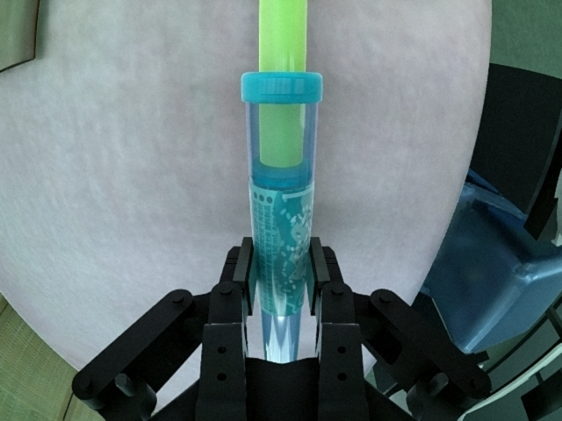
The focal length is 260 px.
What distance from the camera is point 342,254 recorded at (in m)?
0.187

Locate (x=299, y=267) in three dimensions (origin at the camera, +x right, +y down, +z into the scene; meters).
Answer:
(0.009, 0.027, 0.119)

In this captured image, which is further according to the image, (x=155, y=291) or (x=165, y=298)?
(x=155, y=291)

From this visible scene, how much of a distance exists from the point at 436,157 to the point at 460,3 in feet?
0.341

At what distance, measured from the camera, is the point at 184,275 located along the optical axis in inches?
7.89

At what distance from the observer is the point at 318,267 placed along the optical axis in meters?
0.107

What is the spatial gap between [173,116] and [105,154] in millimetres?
59

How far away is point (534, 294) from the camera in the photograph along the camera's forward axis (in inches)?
8.01

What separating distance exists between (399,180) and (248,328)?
0.663 feet

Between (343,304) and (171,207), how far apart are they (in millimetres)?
130

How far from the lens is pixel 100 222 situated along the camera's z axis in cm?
17.1

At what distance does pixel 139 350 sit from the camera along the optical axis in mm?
64

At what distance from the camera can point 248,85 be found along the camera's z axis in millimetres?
78

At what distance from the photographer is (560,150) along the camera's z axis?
0.127m

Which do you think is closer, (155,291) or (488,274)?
(155,291)

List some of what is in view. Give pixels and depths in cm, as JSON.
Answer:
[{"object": "long tubular toy", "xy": [279, 140], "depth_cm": 8.5}]

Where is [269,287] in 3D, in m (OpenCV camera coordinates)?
(-0.006, 0.039, 0.124)

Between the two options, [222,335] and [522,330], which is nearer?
[222,335]
